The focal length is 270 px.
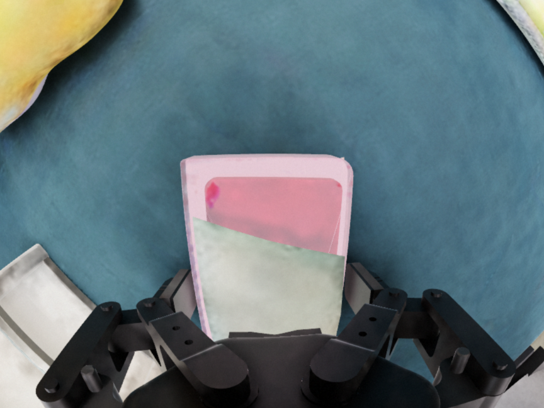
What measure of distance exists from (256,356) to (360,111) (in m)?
0.125

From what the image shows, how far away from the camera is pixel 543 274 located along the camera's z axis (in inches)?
6.81

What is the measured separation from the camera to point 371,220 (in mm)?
148

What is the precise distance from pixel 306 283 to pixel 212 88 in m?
0.112

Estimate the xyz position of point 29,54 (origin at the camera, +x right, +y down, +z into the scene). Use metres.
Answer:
(-0.103, -0.065, 0.067)

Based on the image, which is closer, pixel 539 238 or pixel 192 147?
pixel 192 147

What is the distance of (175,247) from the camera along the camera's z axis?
0.148m

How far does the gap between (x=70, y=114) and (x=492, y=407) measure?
234 millimetres

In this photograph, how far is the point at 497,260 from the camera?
0.162m

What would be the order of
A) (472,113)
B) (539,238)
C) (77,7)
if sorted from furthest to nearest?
(539,238)
(472,113)
(77,7)

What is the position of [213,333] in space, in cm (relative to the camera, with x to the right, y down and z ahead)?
(-3.4, 7.4, 13.9)

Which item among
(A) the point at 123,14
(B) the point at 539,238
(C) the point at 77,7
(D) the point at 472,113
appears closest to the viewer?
(C) the point at 77,7

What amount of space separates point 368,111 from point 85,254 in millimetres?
197

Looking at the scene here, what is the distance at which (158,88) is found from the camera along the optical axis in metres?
0.125

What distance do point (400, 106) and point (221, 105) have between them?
9.8 centimetres

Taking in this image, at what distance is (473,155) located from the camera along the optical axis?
5.49 inches

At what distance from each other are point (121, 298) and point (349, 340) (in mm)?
159

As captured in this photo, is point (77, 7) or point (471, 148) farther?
point (471, 148)

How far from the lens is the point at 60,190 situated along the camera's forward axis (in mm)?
136

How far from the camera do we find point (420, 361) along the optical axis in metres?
0.186

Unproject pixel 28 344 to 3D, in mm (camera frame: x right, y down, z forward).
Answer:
(-140, 77, 91)

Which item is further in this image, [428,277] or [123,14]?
[428,277]

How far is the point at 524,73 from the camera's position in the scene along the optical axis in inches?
4.83
